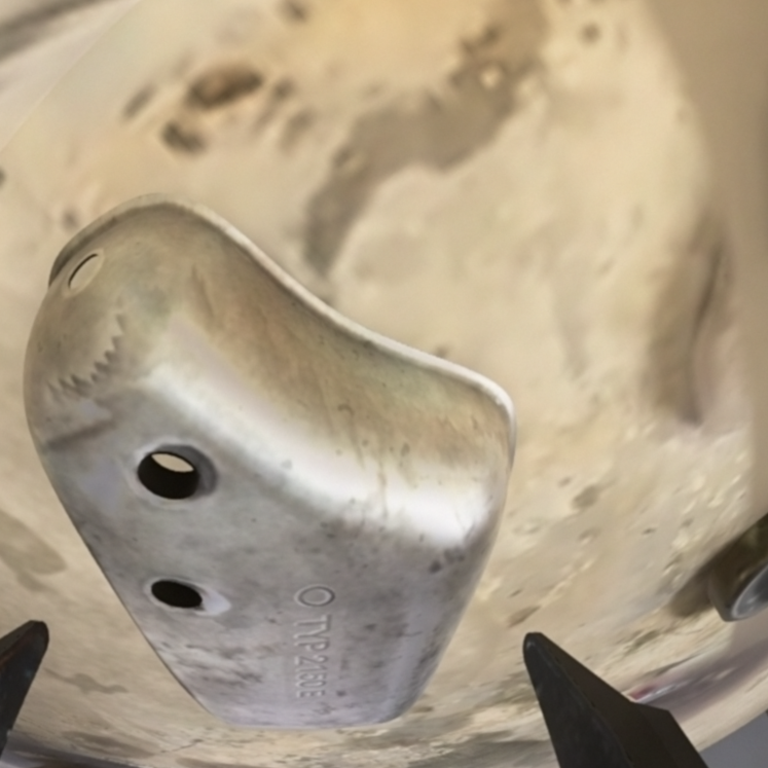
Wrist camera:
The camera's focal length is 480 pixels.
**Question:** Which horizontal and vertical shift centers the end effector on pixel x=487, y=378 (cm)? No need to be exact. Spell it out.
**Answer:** five centimetres to the right; five centimetres up

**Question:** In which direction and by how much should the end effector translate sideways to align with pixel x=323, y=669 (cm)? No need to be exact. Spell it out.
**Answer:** one centimetre to the right

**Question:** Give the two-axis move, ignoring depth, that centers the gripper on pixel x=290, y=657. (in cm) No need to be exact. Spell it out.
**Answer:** zero centimetres to the right; two centimetres down

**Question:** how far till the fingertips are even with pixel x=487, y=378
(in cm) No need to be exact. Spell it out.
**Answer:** two centimetres

